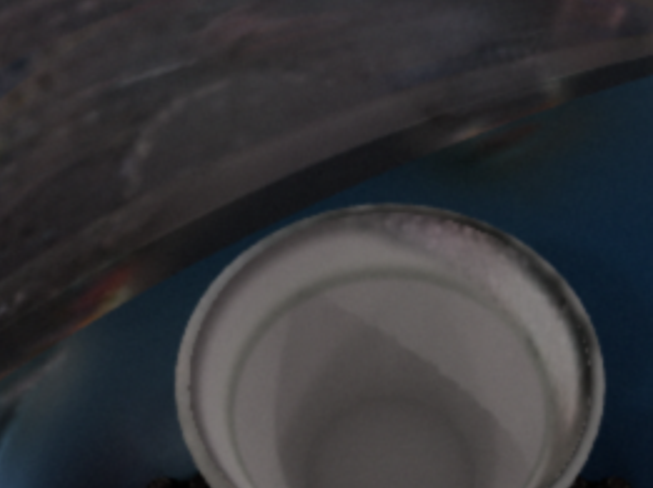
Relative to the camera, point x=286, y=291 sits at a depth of 114mm.
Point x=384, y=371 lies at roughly 138mm from the camera.
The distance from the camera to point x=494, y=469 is 108mm.
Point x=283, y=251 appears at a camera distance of 109mm.
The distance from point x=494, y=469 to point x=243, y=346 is 70mm.
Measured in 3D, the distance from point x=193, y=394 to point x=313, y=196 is 155mm.
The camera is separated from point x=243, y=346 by 105mm.
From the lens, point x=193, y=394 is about 82mm away.
